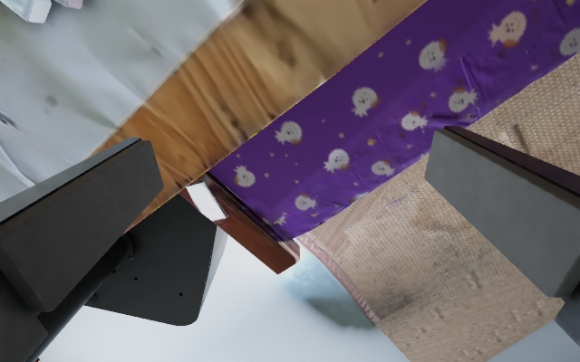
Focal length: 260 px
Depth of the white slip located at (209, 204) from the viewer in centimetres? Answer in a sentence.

Along the camera's viewing axis, the white slip located at (209, 204) is 51.5 centimeters out.

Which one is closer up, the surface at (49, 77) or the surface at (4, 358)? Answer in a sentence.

In the depth comparison of the surface at (49, 77) and the surface at (4, 358), the closer one is the surface at (4, 358).

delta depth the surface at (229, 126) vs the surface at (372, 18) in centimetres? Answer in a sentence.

The surface at (229, 126) sits deeper in the scene than the surface at (372, 18), by 2.6 centimeters.

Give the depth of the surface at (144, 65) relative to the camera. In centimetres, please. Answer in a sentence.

From the lens, the surface at (144, 65) is about 13.0 centimeters away.

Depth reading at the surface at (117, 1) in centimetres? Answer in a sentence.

Looking through the camera, the surface at (117, 1) is about 11.8 centimeters away.

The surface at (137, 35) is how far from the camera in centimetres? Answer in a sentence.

The distance between the lens and the surface at (137, 35) is 12.4 centimeters.

